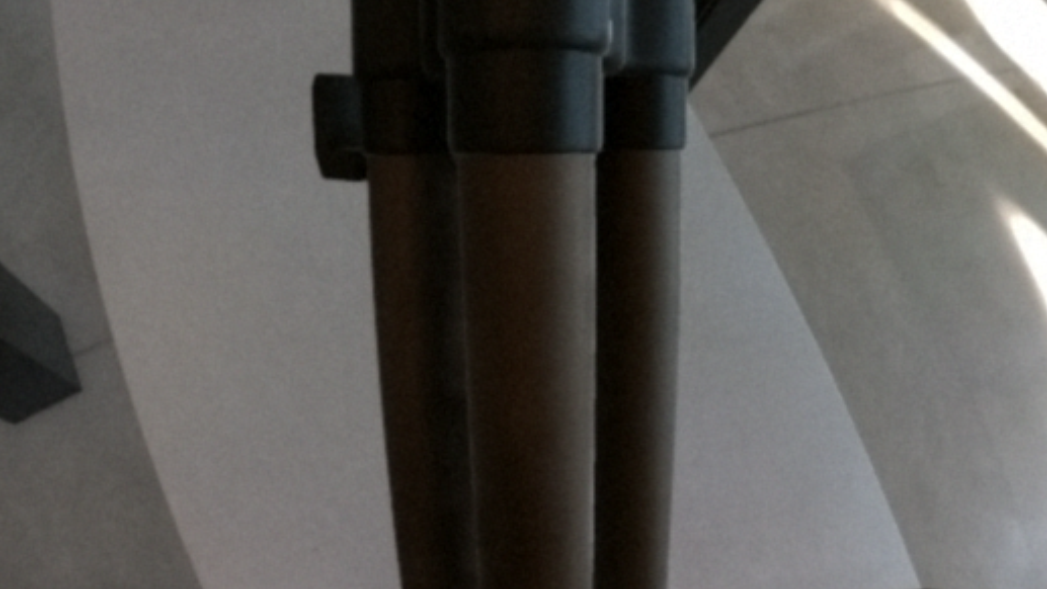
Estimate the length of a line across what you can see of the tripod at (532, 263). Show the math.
Actual size ≈ 5.7 cm
Endpoints: (371, 263), (679, 263)
Apparent size = 679 - 371 = 308 px
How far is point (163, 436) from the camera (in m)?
0.346
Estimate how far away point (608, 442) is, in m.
0.140
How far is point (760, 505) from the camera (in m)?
0.432
